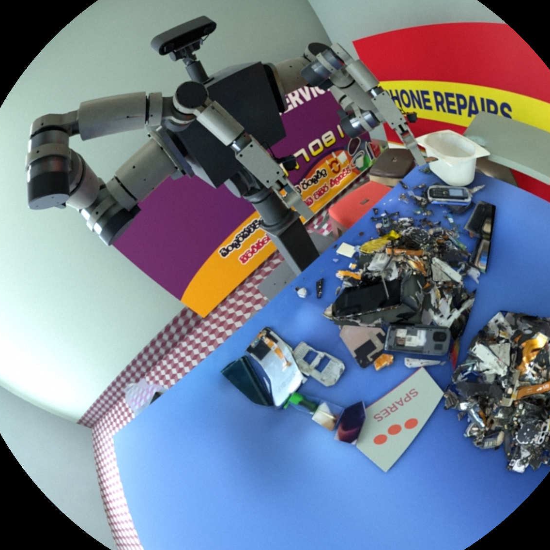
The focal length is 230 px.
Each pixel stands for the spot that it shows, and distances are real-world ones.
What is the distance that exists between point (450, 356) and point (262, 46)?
1829mm

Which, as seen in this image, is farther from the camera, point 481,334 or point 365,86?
point 365,86

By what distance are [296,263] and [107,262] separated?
1.256 meters

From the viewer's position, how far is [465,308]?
0.302m

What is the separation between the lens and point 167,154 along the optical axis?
461 mm

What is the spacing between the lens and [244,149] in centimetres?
32.2

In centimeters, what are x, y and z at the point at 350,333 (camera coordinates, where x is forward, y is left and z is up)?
(40.8, -14.3, -11.3)

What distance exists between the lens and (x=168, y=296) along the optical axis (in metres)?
1.603

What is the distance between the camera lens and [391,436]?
0.845 feet

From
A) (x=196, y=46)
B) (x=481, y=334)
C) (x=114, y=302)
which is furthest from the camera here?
(x=114, y=302)

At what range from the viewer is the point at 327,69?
1.128ft

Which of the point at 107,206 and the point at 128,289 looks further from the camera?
the point at 128,289

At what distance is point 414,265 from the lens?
338 mm

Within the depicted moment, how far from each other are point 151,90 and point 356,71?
1225mm

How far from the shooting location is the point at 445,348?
0.936 feet

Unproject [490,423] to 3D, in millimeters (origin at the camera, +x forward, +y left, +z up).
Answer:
(176, -317, -228)

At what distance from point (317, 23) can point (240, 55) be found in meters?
0.760
